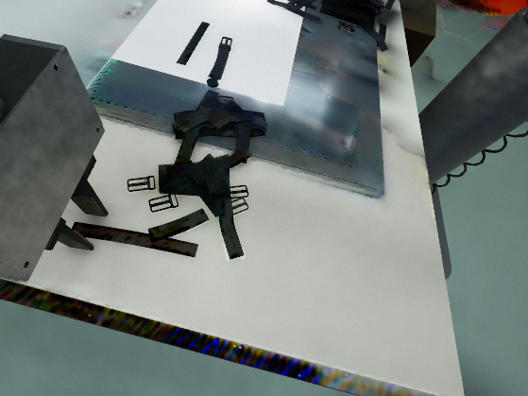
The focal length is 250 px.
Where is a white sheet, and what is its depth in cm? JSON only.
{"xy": [264, 25], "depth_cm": 53.7}
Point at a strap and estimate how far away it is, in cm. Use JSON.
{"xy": [214, 77], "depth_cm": 43.3}
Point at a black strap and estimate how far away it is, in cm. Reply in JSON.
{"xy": [192, 247], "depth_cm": 30.5}
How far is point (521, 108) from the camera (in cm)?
45.3
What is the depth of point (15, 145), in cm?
15.1
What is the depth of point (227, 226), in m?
0.322
